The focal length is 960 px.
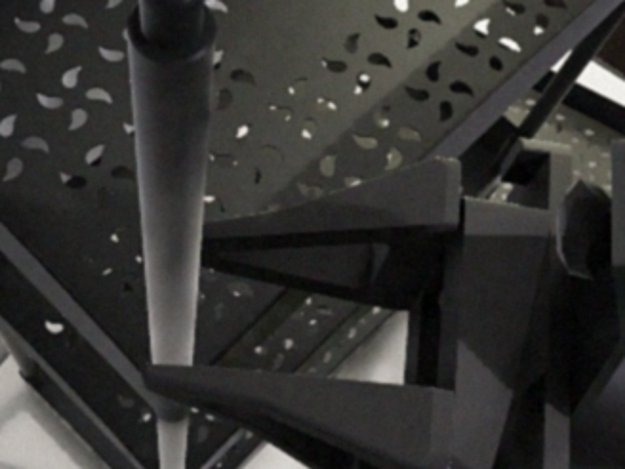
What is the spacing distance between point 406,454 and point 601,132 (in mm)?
859

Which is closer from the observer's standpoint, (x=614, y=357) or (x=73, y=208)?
(x=614, y=357)

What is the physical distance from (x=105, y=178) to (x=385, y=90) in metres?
0.126

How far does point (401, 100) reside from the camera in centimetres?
41.8

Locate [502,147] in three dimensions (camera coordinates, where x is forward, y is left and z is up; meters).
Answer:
(0.672, -0.131, 0.060)

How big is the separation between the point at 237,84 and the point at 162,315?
19.1 cm

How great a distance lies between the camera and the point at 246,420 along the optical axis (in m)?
0.253

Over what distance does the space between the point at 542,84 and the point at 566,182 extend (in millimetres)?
794

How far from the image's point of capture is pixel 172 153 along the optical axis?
0.157 meters

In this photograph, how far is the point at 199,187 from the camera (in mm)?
176

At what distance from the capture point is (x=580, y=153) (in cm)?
99.9

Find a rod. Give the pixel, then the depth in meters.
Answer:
(159, 54), 0.133 meters

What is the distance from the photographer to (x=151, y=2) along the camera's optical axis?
4.95 inches

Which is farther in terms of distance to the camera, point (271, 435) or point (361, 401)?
point (271, 435)

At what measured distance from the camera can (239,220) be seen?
25.2 centimetres

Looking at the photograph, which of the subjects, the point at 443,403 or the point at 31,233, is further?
the point at 31,233

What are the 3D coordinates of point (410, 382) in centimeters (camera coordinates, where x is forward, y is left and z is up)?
(27.7, -2.8, -4.3)

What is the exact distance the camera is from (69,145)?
15.31 inches
